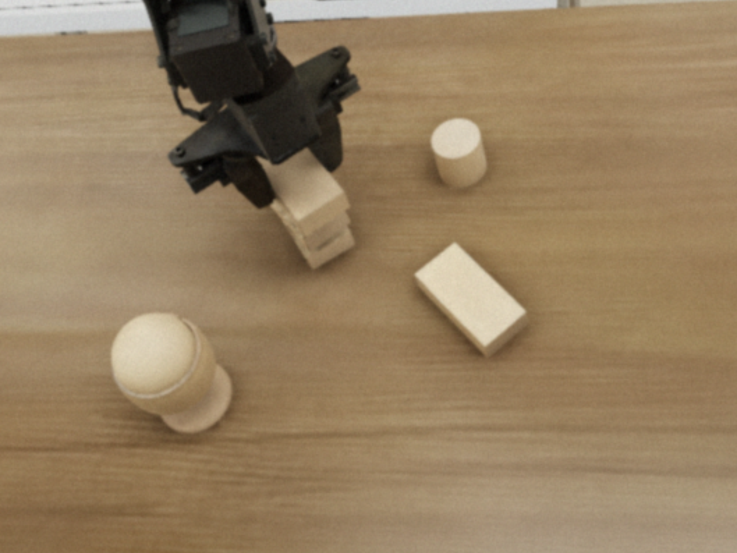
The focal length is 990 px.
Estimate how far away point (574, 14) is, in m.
0.646
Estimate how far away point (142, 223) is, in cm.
61.3
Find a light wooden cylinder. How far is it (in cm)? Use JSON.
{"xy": [461, 158], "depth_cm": 56.3}
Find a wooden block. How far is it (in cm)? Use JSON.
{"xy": [481, 325], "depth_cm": 52.2}
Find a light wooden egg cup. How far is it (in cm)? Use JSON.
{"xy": [205, 407], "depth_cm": 52.9}
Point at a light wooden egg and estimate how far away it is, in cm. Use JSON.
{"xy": [153, 369], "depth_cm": 47.5}
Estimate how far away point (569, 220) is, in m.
0.564
